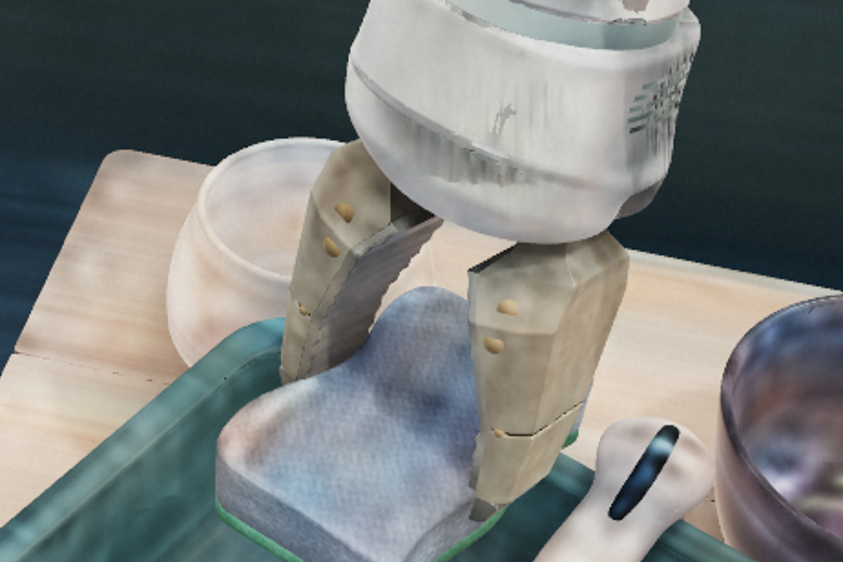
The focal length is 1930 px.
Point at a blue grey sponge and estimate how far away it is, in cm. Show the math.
Position in the image: (400, 416)
Edge pixels: (312, 377), (474, 542)
Size in the image = sqrt((474 - 312)**2 + (542 - 377)**2) = 231 px
Physical size ~ 7.3 cm
Distance from the camera = focal length * physical size / size in the image = 1930 * 7.3 / 231 = 61.0 cm
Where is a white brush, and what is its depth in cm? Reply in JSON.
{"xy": [624, 491], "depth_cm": 66.4}
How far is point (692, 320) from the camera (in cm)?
85.6
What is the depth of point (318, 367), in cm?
62.1
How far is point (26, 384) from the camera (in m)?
0.80
